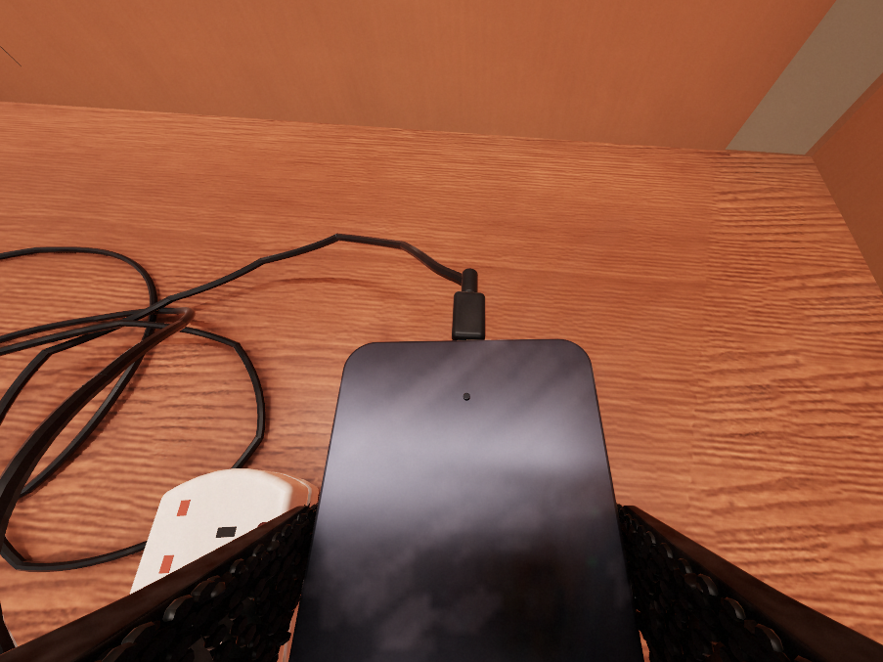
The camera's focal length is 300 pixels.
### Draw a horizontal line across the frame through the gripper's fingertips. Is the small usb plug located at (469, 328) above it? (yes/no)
Yes.

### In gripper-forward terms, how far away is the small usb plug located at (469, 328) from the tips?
Around 1.4 inches to go.

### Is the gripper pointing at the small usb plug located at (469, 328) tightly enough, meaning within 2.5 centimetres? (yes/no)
no

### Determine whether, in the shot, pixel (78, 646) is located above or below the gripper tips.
Pixel (78, 646) appears below the gripper tips in the shot.

